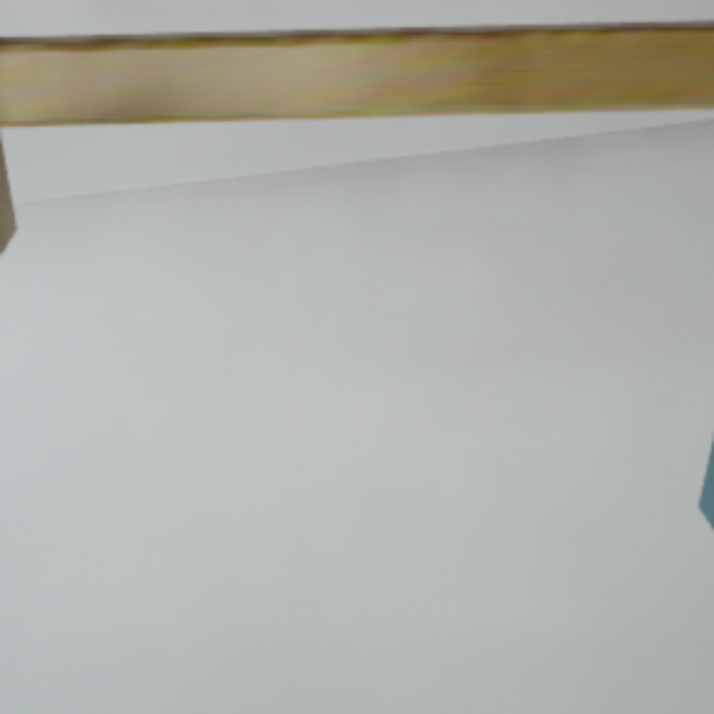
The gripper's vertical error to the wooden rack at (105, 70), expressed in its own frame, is 1.3cm down.
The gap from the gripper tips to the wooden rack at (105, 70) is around 18.2cm.
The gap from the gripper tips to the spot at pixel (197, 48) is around 17.8cm.
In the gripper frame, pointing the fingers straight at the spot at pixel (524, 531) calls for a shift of 12.9cm right and 27.5cm down.
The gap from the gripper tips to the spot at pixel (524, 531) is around 44.6cm.
